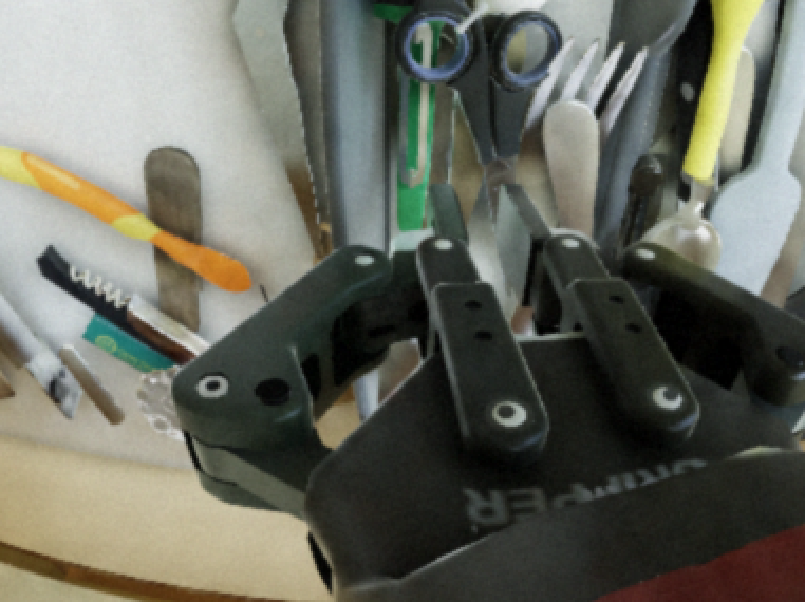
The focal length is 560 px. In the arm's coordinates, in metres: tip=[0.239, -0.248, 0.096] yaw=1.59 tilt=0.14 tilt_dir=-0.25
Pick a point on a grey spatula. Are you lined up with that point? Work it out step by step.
Grey spatula: pixel (757, 208)
Spot straight below the gripper: (457, 146)
Offset right in the image ≈ 0.139 m
Offset up in the image ≈ -0.018 m
Image right, in the arm's axes = (cos(yaw), sin(yaw)) = (cos(1.59), sin(1.59)) = (-0.019, 1.000)
Image up, in the arm's axes = (-sin(yaw), cos(yaw)) = (-1.000, -0.019)
Move = offset right × image right + offset up × image up = 0.139 × (-0.019, 1.000) + (-0.018) × (-1.000, -0.019) = (0.015, 0.139) m
Goal = tip + move = (0.239, -0.248) + (0.015, 0.139) = (0.254, -0.109) m
Length of the move = √(0.015² + 0.139²) = 0.140 m
Lined up (within 0.02 m)? 0.140 ≥ 0.02, so no
